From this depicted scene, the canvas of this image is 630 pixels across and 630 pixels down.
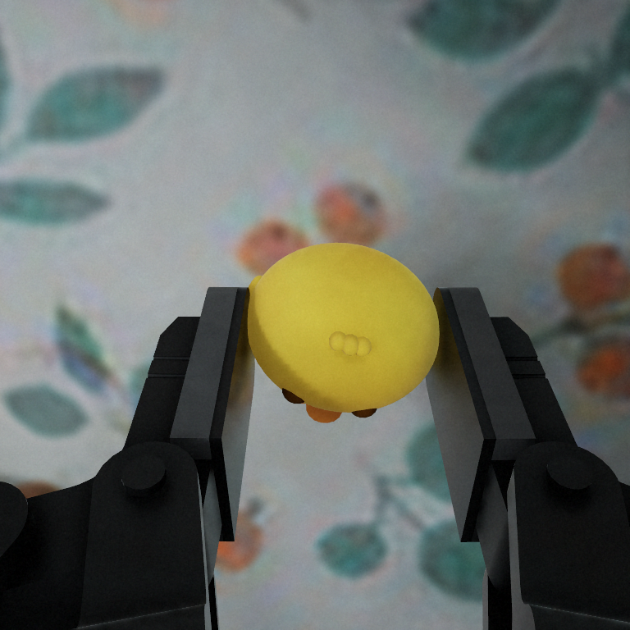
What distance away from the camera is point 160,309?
196mm

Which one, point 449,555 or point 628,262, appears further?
point 449,555

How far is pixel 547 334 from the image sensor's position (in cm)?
19.7

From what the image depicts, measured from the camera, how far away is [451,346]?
100 mm

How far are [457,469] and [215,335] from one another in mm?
42

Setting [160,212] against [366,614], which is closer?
[160,212]

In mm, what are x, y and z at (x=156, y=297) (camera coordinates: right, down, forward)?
(-48, -5, 194)

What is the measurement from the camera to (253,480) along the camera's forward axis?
0.215 metres

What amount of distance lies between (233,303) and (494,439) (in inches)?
1.83

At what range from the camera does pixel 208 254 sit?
190 millimetres

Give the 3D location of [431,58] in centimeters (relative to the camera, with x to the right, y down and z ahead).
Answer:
(3.1, -6.8, 17.3)

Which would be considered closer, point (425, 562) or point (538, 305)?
point (538, 305)

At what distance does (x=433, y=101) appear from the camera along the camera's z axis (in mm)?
176

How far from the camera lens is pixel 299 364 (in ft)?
0.327

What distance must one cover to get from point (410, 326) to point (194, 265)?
0.106 m

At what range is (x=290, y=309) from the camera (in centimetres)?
9.9

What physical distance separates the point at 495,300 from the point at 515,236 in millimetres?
20
